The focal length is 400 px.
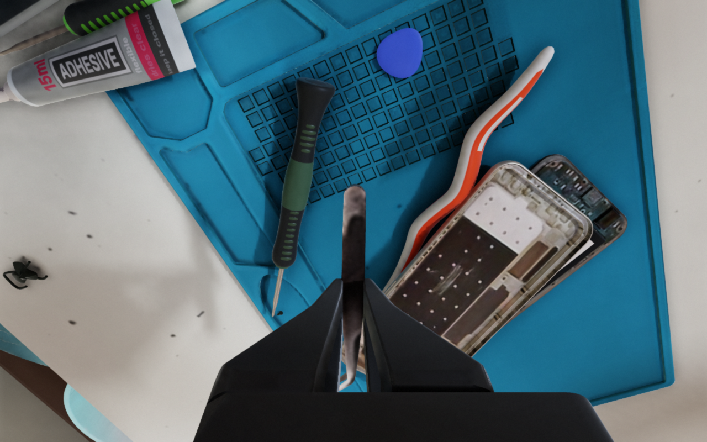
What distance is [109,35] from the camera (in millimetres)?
165

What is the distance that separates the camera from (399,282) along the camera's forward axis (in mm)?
212

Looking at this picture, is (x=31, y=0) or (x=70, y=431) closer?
(x=31, y=0)

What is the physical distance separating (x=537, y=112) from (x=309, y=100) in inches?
4.31

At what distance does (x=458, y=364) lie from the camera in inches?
3.09

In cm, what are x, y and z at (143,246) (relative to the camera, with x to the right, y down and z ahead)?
(-12.1, 1.5, 22.9)

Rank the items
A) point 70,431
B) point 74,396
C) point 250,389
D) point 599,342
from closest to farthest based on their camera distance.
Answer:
point 250,389 → point 599,342 → point 74,396 → point 70,431

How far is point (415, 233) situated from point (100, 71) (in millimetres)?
162

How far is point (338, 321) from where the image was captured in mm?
126

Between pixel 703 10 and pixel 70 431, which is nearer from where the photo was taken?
pixel 703 10

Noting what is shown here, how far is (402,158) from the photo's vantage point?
0.667ft

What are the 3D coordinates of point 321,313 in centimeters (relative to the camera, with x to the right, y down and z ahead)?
(-0.9, 2.5, 10.9)

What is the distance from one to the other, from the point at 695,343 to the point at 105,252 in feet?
1.234

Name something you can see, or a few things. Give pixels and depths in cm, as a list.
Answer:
- phone back cover (478, 275): 22.1 cm
- blue plastic pry pick (400, 52): 17.8 cm
- grey glue tube (86, 67): 16.7 cm
- dark green screwdriver (317, 92): 17.1 cm
- curved tweezers (354, 263): 14.3 cm

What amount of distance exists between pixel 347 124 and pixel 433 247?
0.078 m

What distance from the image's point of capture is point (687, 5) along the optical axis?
17.3 centimetres

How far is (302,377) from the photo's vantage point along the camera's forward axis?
75 mm

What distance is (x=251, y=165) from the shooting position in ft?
0.664
